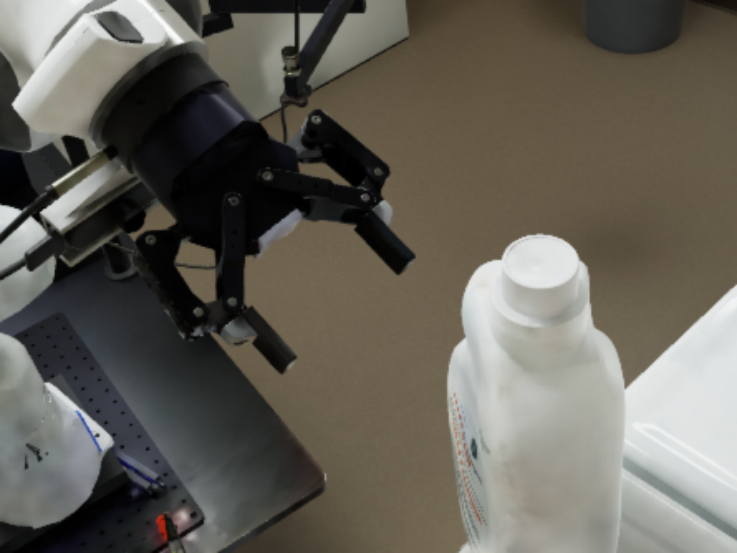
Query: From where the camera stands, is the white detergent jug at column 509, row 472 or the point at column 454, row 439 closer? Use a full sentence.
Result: Of the two, the white detergent jug at column 509, row 472 and the point at column 454, row 439, the one nearest the camera is the white detergent jug at column 509, row 472.
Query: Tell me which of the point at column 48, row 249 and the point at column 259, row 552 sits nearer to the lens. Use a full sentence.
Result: Of the point at column 48, row 249 and the point at column 259, row 552, nearest the camera position is the point at column 48, row 249.
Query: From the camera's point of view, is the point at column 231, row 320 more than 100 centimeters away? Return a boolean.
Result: false
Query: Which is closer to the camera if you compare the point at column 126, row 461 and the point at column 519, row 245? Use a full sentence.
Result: The nearer to the camera, of the point at column 126, row 461 and the point at column 519, row 245, is the point at column 519, row 245.
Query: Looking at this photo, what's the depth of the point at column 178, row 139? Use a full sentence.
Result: The point at column 178, row 139 lies at roughly 55.6 centimeters from the camera.
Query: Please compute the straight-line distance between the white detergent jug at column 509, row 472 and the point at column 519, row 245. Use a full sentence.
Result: The 3D distance between the white detergent jug at column 509, row 472 and the point at column 519, row 245 comes to 13.7 centimeters.
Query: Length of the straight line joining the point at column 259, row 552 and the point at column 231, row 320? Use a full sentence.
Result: Measured in 3D, the distance from the point at column 259, row 552 to the point at column 231, row 320 is 167.4 centimeters.
